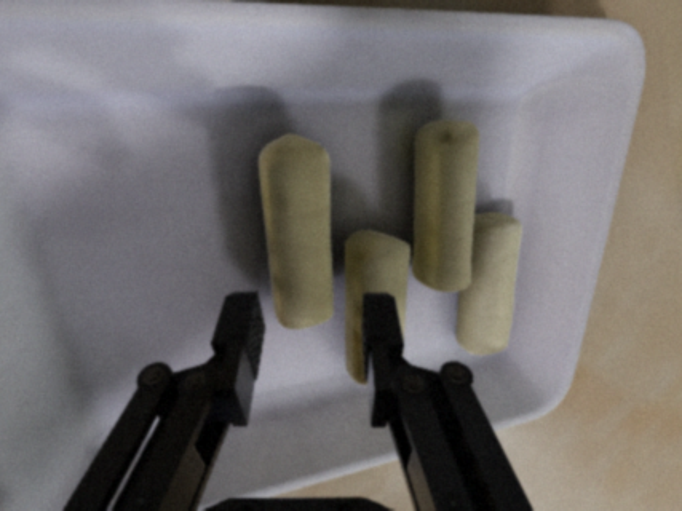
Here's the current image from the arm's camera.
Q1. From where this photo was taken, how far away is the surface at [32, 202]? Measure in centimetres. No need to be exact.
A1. Approx. 12cm

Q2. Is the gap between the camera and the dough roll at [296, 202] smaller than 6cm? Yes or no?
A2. No

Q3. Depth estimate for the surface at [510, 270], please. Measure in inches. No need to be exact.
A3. Approx. 7in

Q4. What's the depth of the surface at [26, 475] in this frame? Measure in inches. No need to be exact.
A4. Approx. 5in

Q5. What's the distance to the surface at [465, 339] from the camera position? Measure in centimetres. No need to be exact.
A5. Approx. 19cm

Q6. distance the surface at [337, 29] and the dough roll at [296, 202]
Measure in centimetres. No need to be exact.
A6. Approx. 5cm

